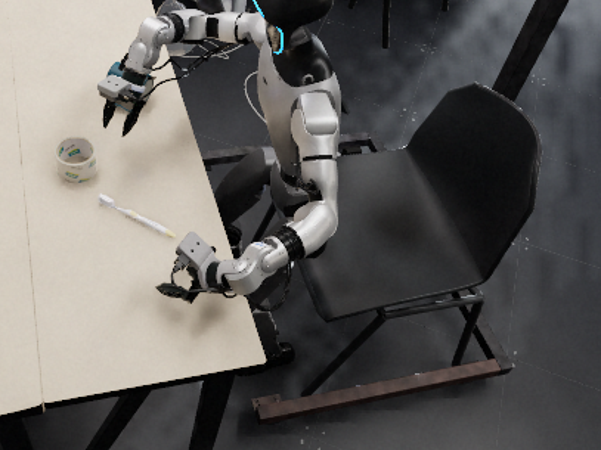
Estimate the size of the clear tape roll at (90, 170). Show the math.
Actual size ≈ 10.5 cm
Edges: (76, 136), (76, 182)
Apparent size = 182 - 136 = 46 px
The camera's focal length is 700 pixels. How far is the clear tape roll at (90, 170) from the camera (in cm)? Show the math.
Depth = focal length * actual size / apparent size = 700 * 10.5 / 46 = 159.8 cm
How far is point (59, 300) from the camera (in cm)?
132.3
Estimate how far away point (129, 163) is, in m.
1.568
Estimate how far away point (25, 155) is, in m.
1.560
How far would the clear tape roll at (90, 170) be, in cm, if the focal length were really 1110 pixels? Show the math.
Depth = focal length * actual size / apparent size = 1110 * 10.5 / 46 = 253.4 cm
